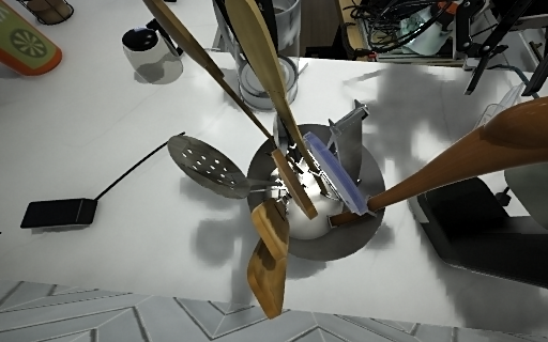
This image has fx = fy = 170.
Which of these is closer to the viewer: the point at <226, 219> or the skimmer at <177, 151>?
Answer: skimmer at <177, 151>
the depth at the wooden utensil at <260, 37>? In centimetres, please.
Answer: 9.0
What's the camera's distance to the wooden spoon at <505, 138>? In centimetres, please.
Answer: 13.4
By how much does the camera's distance to the point at <201, 200> exceed its distance to the point at <534, 190>? In centimetres, please.
Answer: 18.2
Find the depth of the charger at <64, 215>. In centimetres, please.
Answer: 33.1
